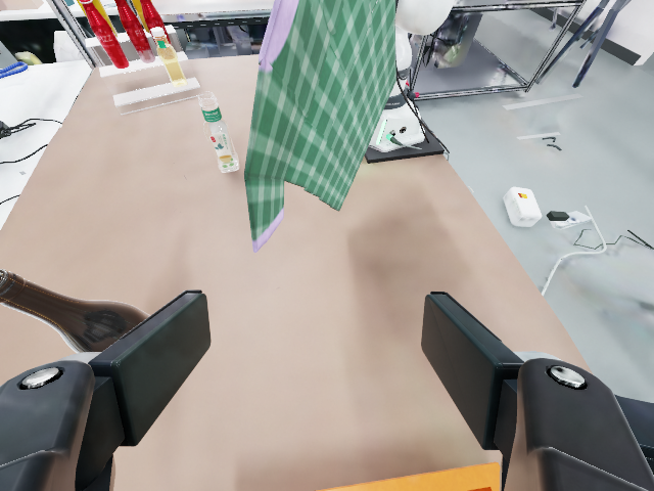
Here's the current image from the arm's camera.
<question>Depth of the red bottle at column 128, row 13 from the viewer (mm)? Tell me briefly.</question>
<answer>Maybe 810 mm.</answer>
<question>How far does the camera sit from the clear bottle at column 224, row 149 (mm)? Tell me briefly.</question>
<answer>It's 694 mm away.</answer>
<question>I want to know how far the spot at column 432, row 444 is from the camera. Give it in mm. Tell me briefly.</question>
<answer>It's about 418 mm away.</answer>
